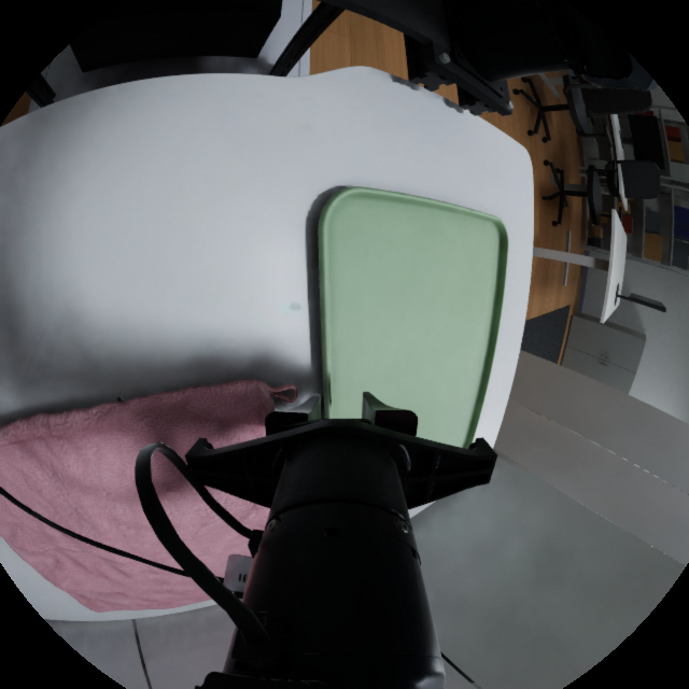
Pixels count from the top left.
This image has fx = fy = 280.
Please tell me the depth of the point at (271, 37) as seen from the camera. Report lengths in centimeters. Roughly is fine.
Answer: The camera is 35 cm from the point at (271, 37).
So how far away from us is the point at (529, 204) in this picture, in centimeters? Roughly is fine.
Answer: The point at (529, 204) sits about 33 cm away.
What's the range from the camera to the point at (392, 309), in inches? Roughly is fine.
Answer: Roughly 10 in.
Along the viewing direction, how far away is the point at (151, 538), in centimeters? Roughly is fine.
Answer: It's 17 cm away.
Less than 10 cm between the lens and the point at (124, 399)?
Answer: No
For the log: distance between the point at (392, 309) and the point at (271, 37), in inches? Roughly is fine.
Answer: Around 29 in, point to point.
